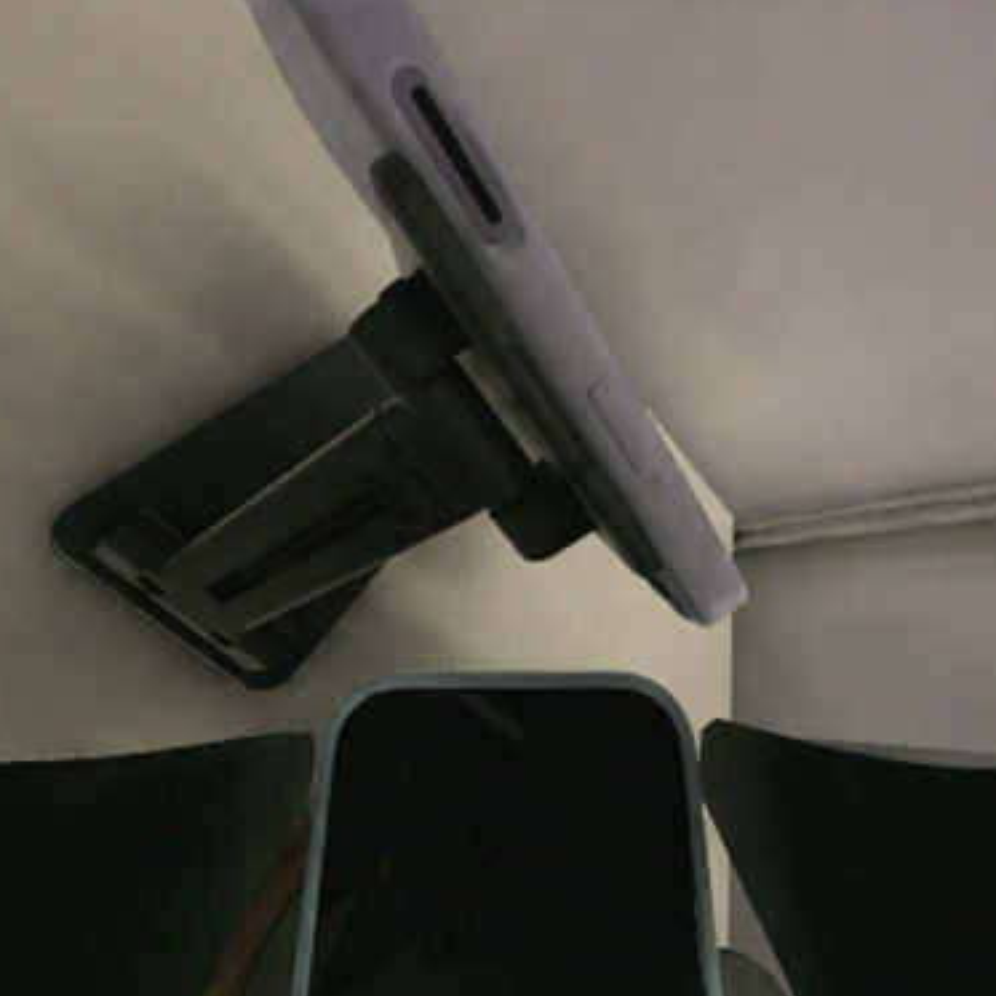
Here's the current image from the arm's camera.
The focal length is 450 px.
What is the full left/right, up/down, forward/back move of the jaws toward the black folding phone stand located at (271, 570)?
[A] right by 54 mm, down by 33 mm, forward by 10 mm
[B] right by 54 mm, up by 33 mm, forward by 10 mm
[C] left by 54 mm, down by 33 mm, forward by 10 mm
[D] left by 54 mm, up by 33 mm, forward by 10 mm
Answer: D
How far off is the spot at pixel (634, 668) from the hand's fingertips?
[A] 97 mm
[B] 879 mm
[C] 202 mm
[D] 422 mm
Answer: C
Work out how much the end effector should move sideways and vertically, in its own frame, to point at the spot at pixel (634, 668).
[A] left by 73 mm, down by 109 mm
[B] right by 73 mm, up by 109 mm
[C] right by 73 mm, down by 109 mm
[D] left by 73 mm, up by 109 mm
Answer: C
